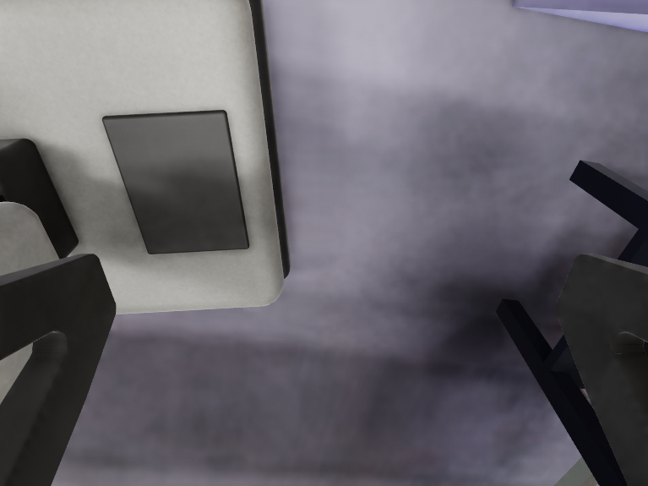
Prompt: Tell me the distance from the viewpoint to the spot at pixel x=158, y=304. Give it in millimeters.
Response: 629 mm, roughly.

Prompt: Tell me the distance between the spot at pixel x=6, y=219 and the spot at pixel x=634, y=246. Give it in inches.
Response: ~30.3 in

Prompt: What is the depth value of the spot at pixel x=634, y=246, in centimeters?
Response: It's about 58.9 cm away.

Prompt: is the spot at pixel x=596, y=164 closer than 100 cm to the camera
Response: Yes

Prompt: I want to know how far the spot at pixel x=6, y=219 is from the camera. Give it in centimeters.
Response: Depth: 29.4 cm.

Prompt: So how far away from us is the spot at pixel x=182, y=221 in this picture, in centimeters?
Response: Depth: 54.1 cm.

